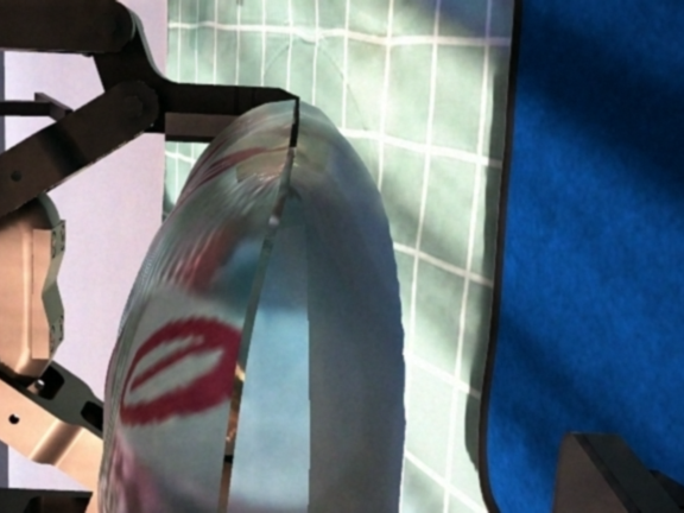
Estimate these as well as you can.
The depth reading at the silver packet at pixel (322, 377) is 4.6 inches.
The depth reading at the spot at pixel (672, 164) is 12.7 inches.
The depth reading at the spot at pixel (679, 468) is 12.8 inches.
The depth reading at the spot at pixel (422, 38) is 18.0 inches.
